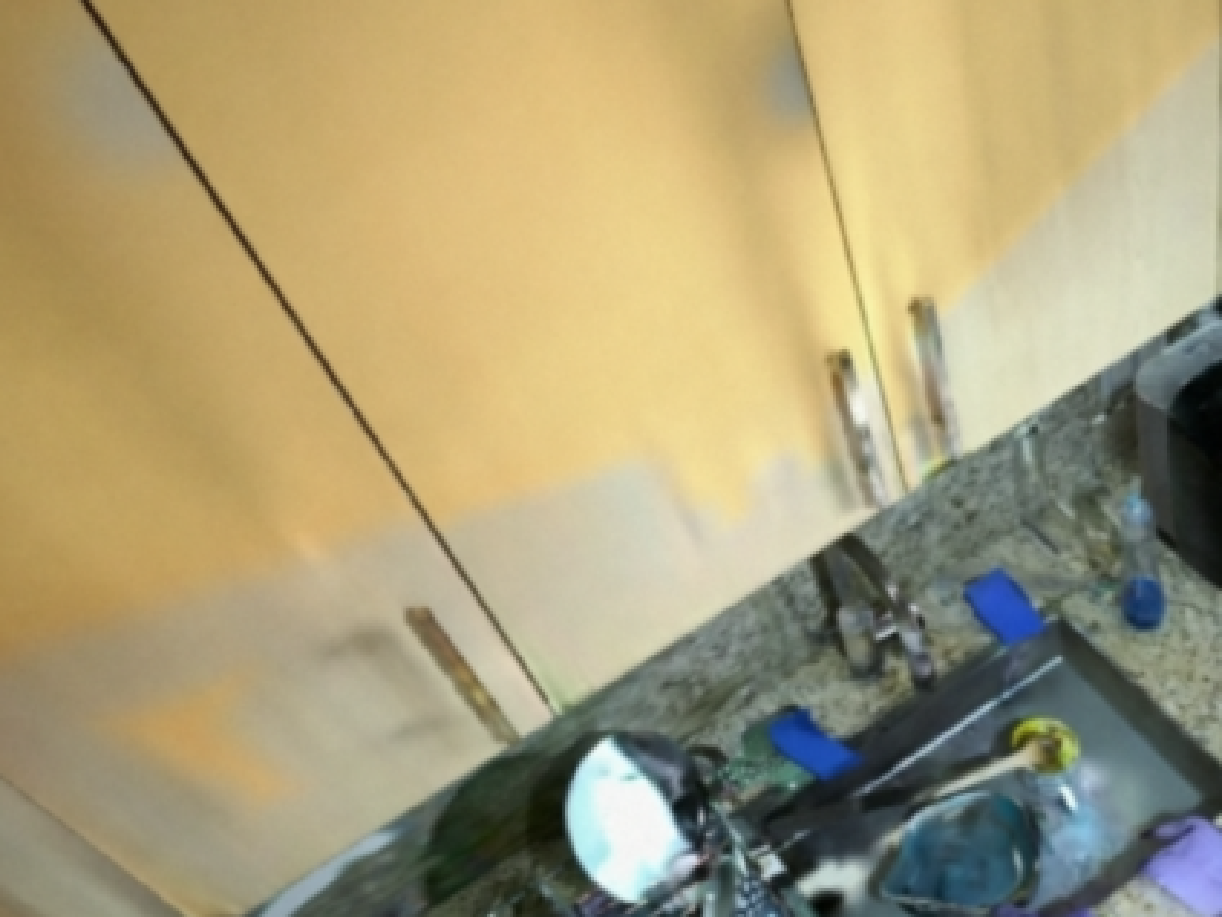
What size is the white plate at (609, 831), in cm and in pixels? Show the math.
True size ~ 20.3 cm
Edges: (636, 729), (636, 901)
Apparent size = 901 - 729 = 172 px
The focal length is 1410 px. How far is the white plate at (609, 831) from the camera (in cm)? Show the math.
Depth = focal length * true size / apparent size = 1410 * 20.3 / 172 = 166.4 cm
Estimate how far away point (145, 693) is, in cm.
105.2
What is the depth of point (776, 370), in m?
1.187
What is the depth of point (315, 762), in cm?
118.8
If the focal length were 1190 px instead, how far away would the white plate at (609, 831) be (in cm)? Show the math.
Depth = focal length * true size / apparent size = 1190 * 20.3 / 172 = 140.4 cm
